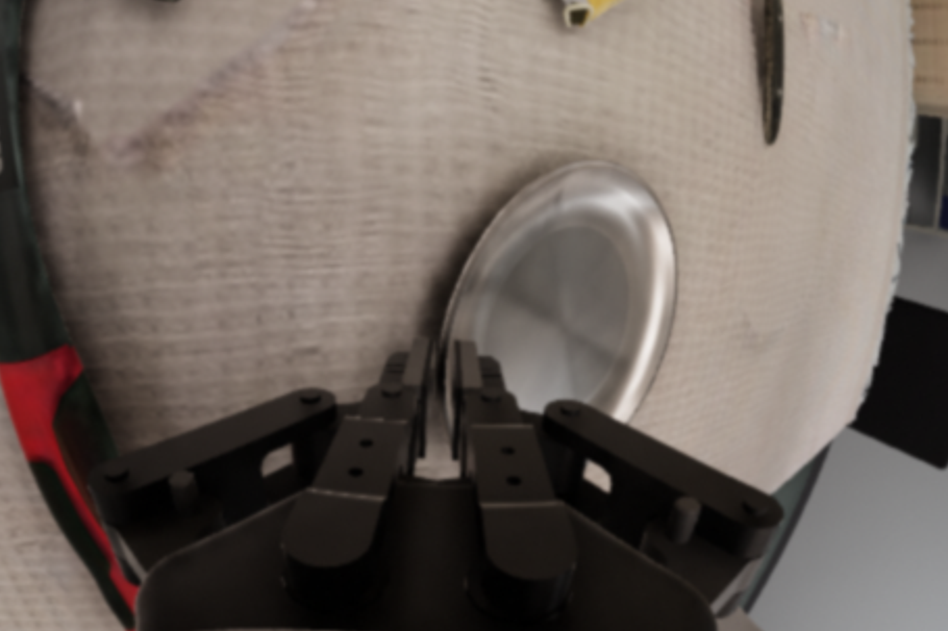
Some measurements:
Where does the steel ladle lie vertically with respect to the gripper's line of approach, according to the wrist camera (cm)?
up: 13.5 centimetres
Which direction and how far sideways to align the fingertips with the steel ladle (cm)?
right: 19.3 centimetres
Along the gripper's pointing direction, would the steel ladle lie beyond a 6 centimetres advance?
yes
